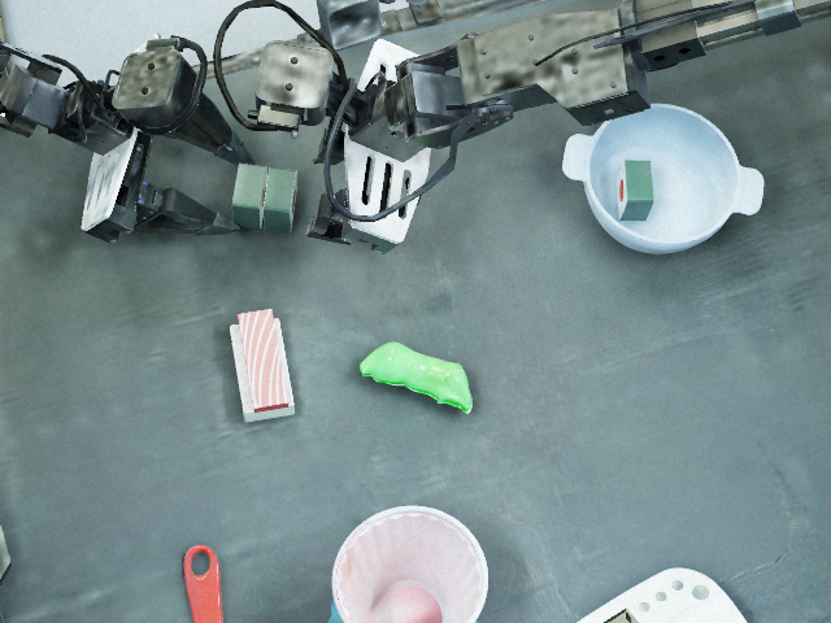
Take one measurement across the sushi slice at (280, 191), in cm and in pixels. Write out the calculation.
Real size ≈ 4.8 cm
Edges: (275, 229), (284, 168)
Apparent size = √((284 - 275)² + (229 - 168)²) = 62 px
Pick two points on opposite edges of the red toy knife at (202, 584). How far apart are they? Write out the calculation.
Real size ≈ 2.4 cm
Edges: (186, 585), (220, 583)
Apparent size = √((220 - 186)² + (585 - 583)²) = 34 px
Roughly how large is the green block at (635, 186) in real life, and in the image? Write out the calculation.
Real size ≈ 4.8 cm
Edges: (635, 159), (635, 220)
Apparent size = 220 - 159 = 61 px
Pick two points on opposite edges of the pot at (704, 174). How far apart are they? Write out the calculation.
Real size ≈ 12.4 cm
Edges: (593, 213), (726, 139)
Apparent size = √((726 - 593)² + (213 - 139)²) = 152 px
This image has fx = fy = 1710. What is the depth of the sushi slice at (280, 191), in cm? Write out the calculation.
Distance from the camera = focal length · real size / apparent size = 1710 · 4.8 / 62 = 132.4 cm
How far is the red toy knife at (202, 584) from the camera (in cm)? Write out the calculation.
Distance from the camera = focal length · real size / apparent size = 1710 · 2.4 / 34 = 120.7 cm
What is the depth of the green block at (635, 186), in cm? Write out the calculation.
Distance from the camera = focal length · real size / apparent size = 1710 · 4.8 / 61 = 134.6 cm
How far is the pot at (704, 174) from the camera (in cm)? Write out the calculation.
Distance from the camera = focal length · real size / apparent size = 1710 · 12.4 / 152 = 139.5 cm
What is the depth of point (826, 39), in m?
1.428
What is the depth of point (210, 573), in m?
1.217
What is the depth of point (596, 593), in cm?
123.3
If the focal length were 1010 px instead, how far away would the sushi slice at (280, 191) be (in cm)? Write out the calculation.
Distance from the camera = focal length · real size / apparent size = 1010 · 4.8 / 62 = 78.2 cm
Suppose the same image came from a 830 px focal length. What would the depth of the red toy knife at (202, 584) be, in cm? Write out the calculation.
Distance from the camera = focal length · real size / apparent size = 830 · 2.4 / 34 = 58.6 cm
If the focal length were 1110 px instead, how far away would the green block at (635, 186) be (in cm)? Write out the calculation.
Distance from the camera = focal length · real size / apparent size = 1110 · 4.8 / 61 = 87.3 cm
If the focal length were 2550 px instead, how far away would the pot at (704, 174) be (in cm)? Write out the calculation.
Distance from the camera = focal length · real size / apparent size = 2550 · 12.4 / 152 = 208.0 cm
